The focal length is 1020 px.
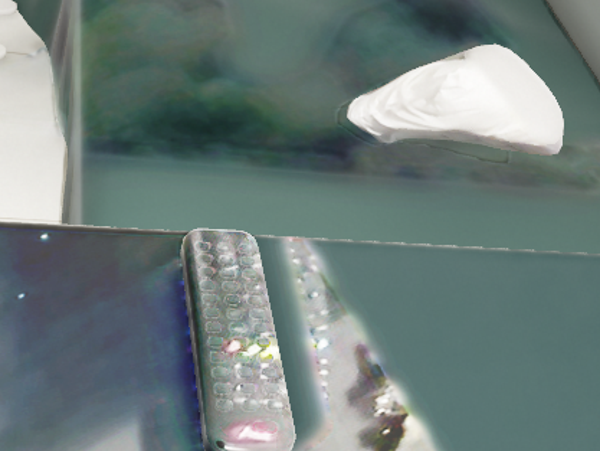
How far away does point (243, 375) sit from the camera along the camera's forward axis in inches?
20.97

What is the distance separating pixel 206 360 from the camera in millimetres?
537

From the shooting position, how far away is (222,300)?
57.2cm

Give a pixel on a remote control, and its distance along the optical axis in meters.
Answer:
[228,375], 0.532 meters

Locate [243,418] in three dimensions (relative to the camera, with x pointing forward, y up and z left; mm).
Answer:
(514, -97, 28)

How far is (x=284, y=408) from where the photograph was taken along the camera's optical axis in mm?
524

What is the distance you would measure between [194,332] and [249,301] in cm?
3.7

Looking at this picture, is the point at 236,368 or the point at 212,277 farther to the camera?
the point at 212,277

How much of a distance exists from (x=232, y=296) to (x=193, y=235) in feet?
0.174

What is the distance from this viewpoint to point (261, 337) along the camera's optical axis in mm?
555

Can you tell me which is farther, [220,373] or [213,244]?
[213,244]

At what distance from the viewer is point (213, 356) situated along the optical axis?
0.538m

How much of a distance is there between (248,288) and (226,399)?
82mm

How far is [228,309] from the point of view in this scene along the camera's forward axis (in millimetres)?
568

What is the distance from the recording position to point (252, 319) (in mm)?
566

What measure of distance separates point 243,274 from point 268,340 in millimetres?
52

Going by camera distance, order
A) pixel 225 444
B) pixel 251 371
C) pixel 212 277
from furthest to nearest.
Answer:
pixel 212 277
pixel 251 371
pixel 225 444

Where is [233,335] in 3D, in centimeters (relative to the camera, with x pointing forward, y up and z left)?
(55.4, -5.9, 3.6)
